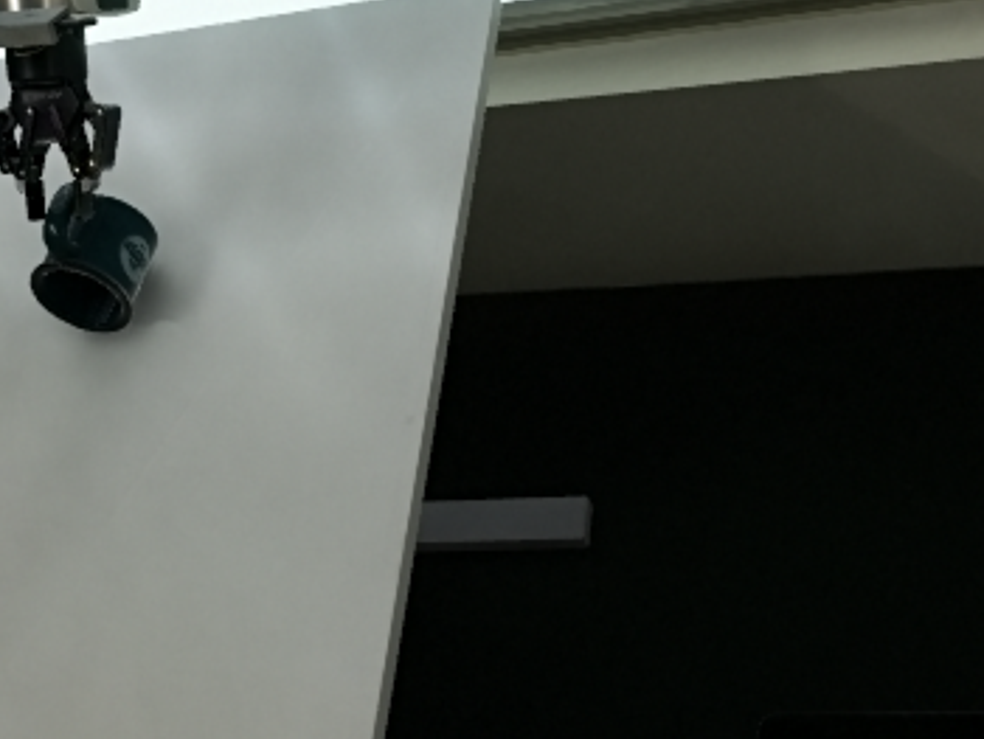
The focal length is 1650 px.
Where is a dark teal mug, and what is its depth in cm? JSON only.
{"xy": [113, 259], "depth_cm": 155.5}
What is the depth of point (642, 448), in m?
2.324
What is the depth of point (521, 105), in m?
2.017
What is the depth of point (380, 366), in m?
1.473
